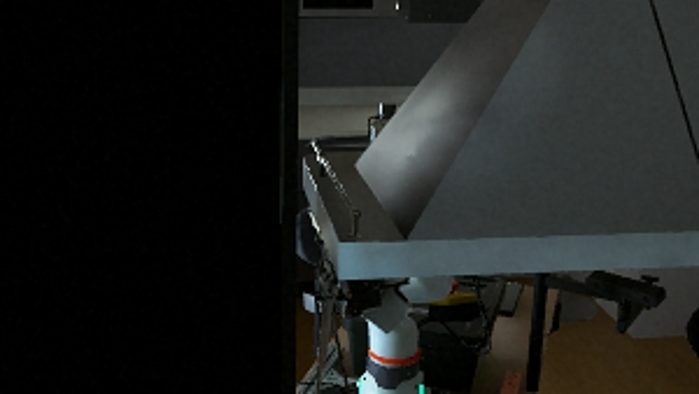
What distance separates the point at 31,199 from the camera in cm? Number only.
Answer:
136
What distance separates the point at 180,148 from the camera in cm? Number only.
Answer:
137
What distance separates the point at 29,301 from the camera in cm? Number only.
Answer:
139
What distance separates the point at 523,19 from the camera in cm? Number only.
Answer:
144
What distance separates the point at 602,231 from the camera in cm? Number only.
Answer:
148
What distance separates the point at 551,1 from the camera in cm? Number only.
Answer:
139
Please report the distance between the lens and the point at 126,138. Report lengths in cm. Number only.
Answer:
136
